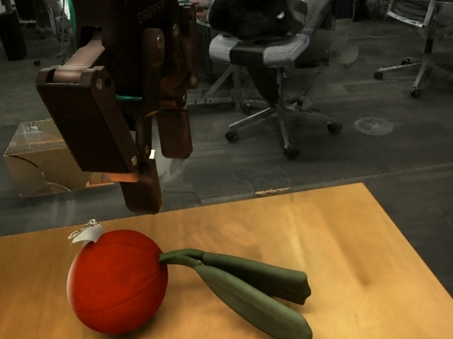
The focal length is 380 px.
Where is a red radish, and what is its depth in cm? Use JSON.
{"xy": [106, 280], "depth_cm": 27.5}
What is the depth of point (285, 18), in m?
1.594
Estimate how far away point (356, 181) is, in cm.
188.0
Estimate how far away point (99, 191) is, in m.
1.931
